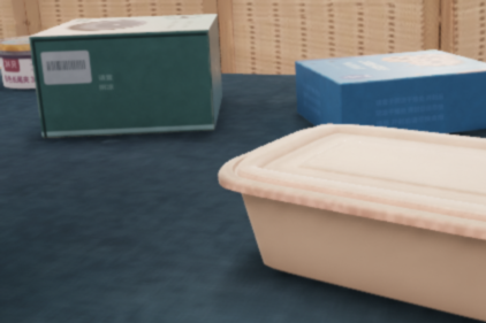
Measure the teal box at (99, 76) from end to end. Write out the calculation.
Physical size: about 18.0 cm
Edges: (34, 79), (220, 71)
Size in the image = sqrt((220 - 34)^2 + (79 - 71)^2) = 186 px
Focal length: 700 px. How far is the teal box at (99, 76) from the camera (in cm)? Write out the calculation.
Depth = focal length * physical size / size in the image = 700 * 18.0 / 186 = 67.7 cm
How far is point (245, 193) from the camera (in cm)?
33.4
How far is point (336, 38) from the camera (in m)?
1.368
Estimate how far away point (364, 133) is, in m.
0.414
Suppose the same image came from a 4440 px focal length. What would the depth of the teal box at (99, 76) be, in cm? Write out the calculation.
Depth = focal length * physical size / size in the image = 4440 * 18.0 / 186 = 429.7 cm
